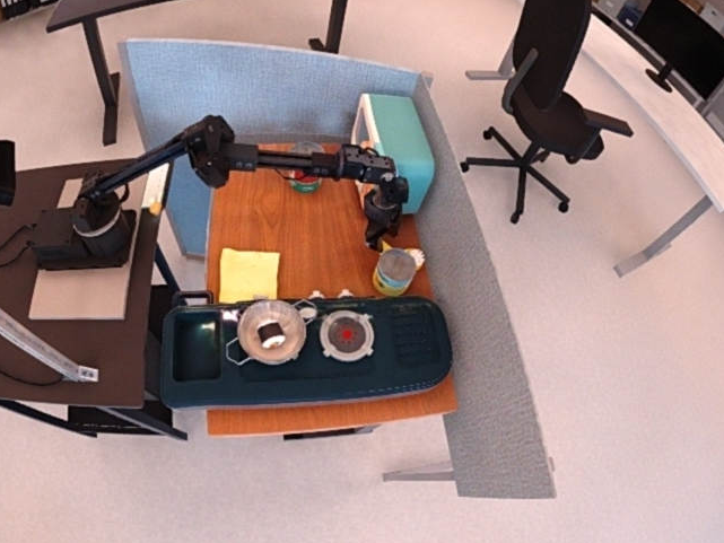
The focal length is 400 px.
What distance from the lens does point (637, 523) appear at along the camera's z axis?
3.820ft

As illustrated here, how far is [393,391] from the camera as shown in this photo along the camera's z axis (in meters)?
0.572

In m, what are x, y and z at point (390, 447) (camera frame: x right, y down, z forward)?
(0.090, 0.586, 1.237)

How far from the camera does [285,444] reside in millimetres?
1188

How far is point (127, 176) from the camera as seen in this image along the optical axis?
1.681 ft

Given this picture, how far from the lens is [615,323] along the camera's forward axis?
1.637 m

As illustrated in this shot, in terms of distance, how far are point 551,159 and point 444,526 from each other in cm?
202.7

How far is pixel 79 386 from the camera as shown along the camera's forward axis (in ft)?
1.715

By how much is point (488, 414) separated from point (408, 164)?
425 mm

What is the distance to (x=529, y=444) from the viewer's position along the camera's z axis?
1.423 feet

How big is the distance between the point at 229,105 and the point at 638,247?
7.293 feet

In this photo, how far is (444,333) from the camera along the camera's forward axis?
24.79 inches

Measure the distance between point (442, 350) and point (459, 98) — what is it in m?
2.090

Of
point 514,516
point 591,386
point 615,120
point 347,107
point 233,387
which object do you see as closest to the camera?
point 233,387

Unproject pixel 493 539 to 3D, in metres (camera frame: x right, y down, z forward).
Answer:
(0.442, 0.930, 1.113)

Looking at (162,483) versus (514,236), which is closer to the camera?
(162,483)

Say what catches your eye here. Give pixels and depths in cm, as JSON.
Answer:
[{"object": "silver metal bowl", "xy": [296, 322], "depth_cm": 58.0}]
